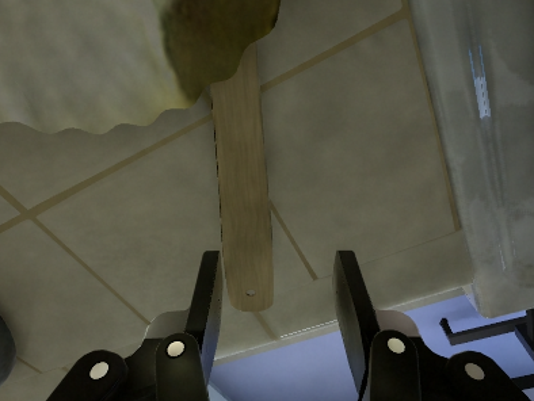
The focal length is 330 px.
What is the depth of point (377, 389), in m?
0.080
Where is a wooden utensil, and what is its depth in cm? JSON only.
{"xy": [240, 103], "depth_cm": 13.0}
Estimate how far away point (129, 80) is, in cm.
8.9
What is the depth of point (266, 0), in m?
0.071
